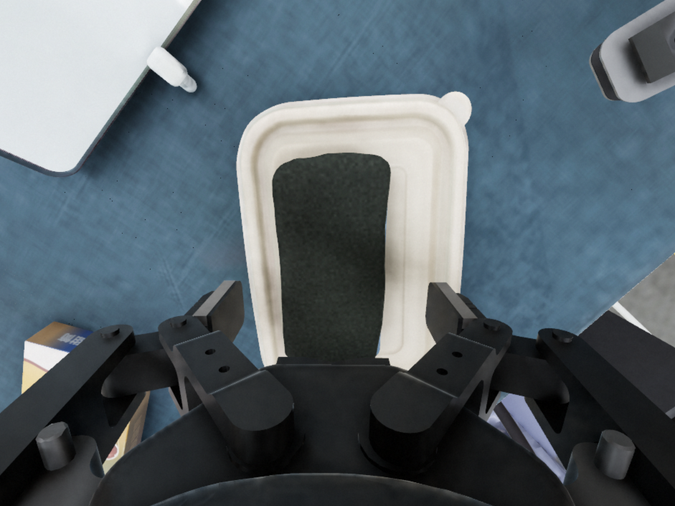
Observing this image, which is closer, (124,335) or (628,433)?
(628,433)

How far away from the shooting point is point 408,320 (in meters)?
0.199

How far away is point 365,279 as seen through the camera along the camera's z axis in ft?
0.548

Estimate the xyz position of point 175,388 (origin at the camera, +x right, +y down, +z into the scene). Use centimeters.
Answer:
(-5.2, 4.4, 10.2)

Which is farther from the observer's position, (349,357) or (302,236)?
(349,357)

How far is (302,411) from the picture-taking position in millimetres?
70

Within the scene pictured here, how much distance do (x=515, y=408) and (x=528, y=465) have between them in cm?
54.7

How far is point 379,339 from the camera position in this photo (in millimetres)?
179

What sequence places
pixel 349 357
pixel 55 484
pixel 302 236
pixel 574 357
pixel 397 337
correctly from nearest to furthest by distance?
pixel 55 484
pixel 574 357
pixel 302 236
pixel 349 357
pixel 397 337

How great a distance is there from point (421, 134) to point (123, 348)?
0.159m

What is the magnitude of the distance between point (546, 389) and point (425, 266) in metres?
0.098

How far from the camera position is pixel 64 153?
7.46 inches

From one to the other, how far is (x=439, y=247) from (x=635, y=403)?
4.95 inches

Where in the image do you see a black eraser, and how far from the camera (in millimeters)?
(326, 324), 174 millimeters

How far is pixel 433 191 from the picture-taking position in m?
0.178

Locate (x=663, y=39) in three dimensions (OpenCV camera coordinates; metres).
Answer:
(0.086, -0.057, 0.088)

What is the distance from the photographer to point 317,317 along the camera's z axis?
17.3 centimetres

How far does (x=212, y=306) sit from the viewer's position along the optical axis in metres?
0.118
